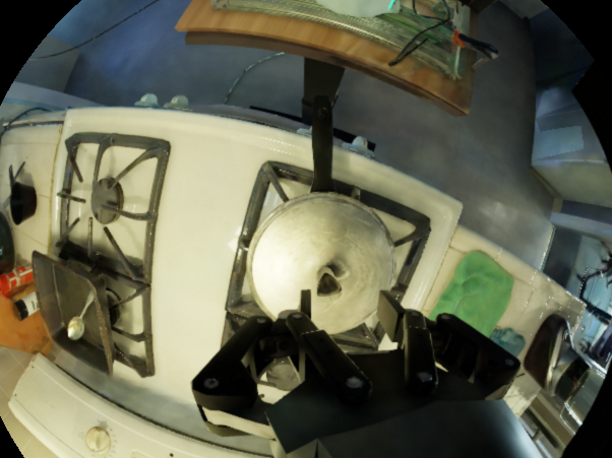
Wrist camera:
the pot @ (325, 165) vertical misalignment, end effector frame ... up by 11 centimetres
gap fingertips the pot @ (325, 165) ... 14 centimetres
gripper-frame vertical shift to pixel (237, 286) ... down by 6 centimetres
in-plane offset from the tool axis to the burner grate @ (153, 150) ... left by 24 centimetres and up by 15 centimetres
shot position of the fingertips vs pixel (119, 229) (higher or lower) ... lower
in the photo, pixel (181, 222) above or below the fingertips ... above
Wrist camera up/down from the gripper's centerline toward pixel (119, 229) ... up
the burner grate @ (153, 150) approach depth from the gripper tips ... 14 centimetres
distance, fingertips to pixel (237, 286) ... 21 centimetres
